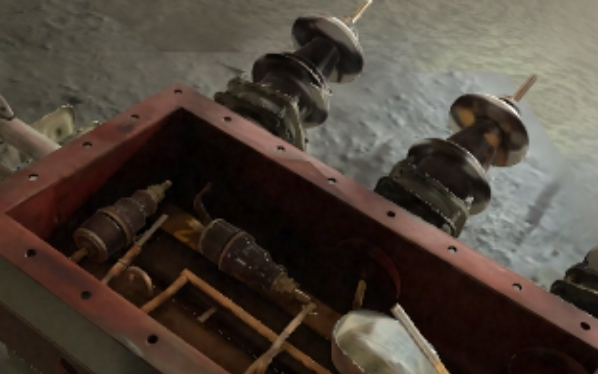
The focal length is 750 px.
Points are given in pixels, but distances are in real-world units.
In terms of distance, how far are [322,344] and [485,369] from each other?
8.03 inches

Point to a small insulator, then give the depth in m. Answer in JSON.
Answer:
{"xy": [276, 279], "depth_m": 0.843}

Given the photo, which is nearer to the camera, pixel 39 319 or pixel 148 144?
pixel 39 319

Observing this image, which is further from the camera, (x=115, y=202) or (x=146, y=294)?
(x=115, y=202)

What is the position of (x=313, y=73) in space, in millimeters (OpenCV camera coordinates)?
(20, -154, 1041)

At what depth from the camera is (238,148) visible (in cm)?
94.0

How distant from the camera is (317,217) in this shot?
91.4 centimetres

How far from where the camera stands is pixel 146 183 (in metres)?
0.984

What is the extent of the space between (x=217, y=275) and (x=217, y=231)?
0.054m

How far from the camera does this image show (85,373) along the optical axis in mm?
743

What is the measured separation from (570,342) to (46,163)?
0.607 metres

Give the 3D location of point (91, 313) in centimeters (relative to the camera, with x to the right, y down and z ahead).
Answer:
(-19.7, 12.0, 70.9)

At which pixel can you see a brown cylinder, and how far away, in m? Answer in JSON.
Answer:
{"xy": [94, 229], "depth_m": 0.858}

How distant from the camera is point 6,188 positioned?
82.0cm

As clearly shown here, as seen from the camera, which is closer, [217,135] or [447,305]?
[447,305]

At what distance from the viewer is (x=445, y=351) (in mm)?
892

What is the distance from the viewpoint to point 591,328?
0.769 m

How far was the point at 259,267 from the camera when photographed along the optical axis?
849 mm

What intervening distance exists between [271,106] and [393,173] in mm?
190
